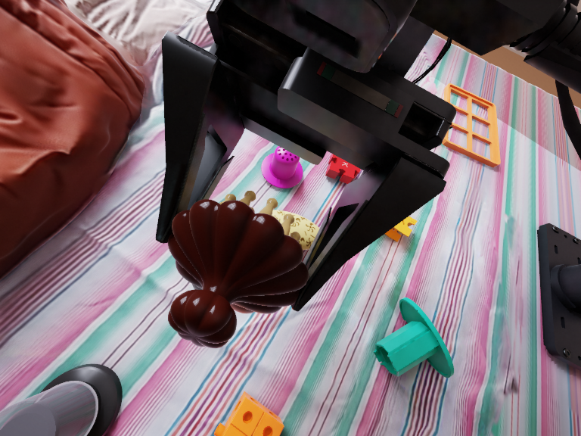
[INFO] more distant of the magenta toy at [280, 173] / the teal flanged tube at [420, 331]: magenta toy
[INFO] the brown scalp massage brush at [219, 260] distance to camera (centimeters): 9.2
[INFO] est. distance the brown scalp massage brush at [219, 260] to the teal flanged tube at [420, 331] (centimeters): 24.0
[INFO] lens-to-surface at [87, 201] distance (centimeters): 24.5
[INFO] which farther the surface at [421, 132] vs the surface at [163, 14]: surface at [163, 14]
